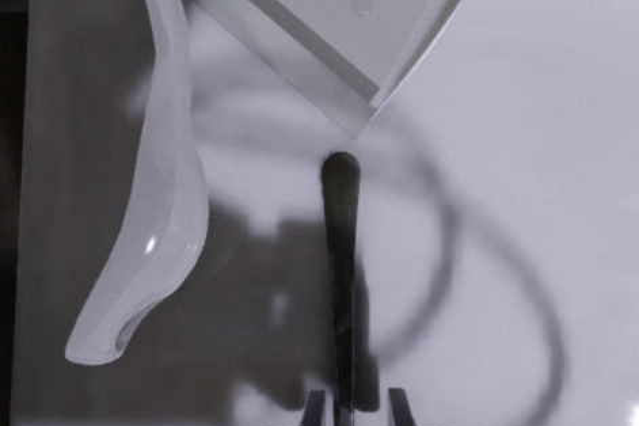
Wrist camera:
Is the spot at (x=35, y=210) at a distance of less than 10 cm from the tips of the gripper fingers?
Nope

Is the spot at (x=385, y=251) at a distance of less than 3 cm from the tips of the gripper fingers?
Nope

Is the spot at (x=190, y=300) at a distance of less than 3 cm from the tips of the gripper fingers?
Nope

